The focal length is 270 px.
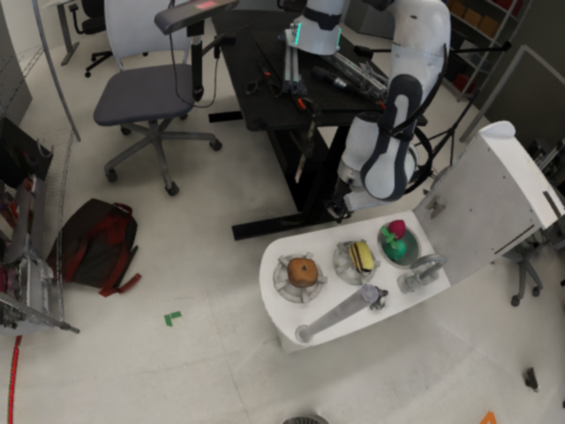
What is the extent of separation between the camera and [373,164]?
1.615 feet

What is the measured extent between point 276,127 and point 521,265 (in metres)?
1.823

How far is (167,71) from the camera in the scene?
1127mm

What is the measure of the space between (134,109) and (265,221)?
2.528 ft

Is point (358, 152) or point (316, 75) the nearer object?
point (358, 152)

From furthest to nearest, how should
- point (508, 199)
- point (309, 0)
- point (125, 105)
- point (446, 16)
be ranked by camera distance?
point (125, 105)
point (309, 0)
point (508, 199)
point (446, 16)

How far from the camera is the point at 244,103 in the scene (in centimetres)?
64.2

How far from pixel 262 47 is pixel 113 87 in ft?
2.488

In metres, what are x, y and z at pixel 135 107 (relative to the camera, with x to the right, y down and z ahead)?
(-0.613, -0.436, 0.953)

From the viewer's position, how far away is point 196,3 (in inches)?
14.35

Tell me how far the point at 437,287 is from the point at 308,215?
658 mm

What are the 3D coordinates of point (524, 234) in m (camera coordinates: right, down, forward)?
(0.593, 0.055, 0.471)

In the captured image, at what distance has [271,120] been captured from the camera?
2.034ft

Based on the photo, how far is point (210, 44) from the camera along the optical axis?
66.4 centimetres

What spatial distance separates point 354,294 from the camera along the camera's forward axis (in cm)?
33.0

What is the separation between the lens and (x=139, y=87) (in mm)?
1028

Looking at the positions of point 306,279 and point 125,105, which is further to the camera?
point 125,105
